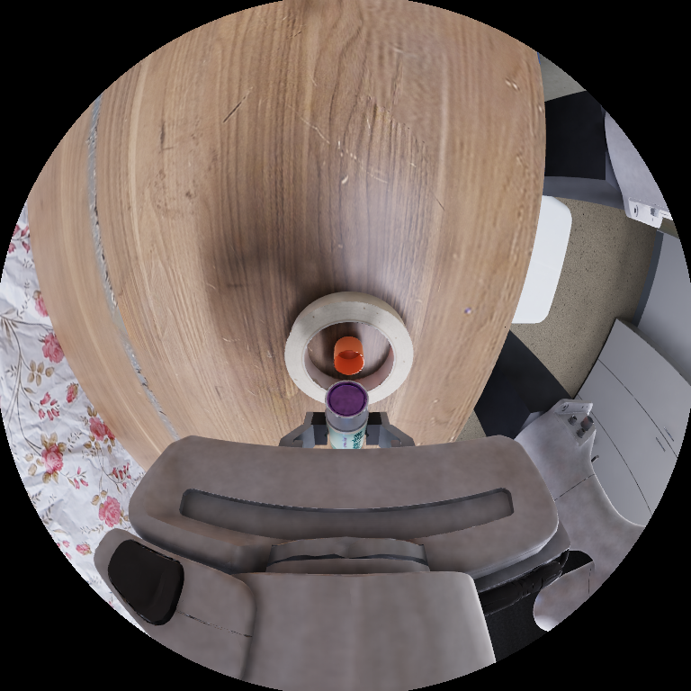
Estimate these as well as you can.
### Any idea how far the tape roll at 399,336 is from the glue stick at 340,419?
I'd say 99 millimetres.

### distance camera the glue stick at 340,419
Around 125 millimetres.

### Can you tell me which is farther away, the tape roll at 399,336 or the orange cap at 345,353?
Looks like the orange cap.

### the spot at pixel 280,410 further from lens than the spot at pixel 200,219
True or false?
true

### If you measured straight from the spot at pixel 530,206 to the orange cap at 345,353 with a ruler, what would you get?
Somewhere around 232 millimetres.

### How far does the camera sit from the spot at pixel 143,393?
Maybe 276 millimetres.

